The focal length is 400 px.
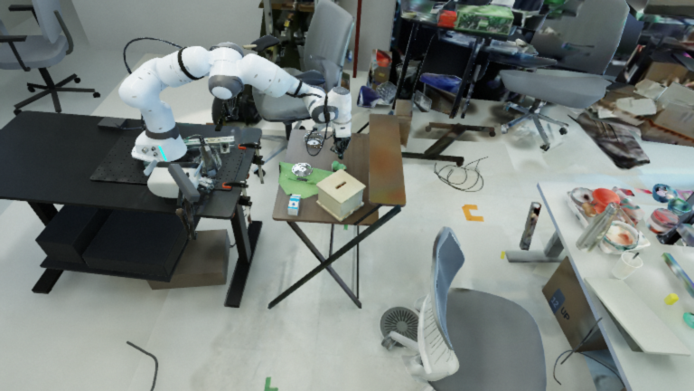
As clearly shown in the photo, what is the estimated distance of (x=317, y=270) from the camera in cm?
187.4

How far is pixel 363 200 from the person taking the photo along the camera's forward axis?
1.765 metres

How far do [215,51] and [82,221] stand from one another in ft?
4.090

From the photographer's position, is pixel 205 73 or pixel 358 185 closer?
pixel 205 73

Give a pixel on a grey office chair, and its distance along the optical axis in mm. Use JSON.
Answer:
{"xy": [480, 356], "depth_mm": 1550}

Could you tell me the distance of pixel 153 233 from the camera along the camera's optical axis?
2.077 meters

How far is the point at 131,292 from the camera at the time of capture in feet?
7.184

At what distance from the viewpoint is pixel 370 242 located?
249.8 centimetres

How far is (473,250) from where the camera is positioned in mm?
2482

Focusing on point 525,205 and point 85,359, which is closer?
point 85,359

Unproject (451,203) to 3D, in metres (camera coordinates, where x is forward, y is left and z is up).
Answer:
(2.766, -0.723, -0.053)

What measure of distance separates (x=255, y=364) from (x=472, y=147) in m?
2.275

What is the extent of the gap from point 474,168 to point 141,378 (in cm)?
249.3

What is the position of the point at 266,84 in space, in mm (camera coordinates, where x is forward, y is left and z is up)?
(1433, 290, 397)

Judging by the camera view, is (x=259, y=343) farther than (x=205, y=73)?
Yes

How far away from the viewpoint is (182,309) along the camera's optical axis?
83.95 inches

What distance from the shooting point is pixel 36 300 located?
7.018 ft

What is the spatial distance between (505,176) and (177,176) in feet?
7.972

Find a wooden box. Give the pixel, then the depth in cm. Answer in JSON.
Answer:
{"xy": [328, 194], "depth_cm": 162.6}

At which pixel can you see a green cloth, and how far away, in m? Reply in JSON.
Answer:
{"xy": [302, 184], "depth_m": 1.813}
